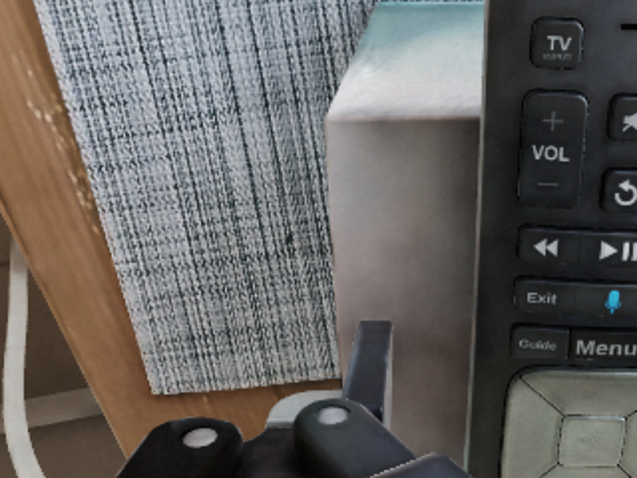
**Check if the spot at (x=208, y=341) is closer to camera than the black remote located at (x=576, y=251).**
no

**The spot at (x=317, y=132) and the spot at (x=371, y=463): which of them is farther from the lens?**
the spot at (x=317, y=132)

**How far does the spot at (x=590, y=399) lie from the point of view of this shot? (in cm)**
13.8 cm

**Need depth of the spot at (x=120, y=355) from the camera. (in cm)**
35.3 cm

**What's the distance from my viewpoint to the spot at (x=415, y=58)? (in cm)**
18.6 cm

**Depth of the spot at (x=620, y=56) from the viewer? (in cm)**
11.0 cm

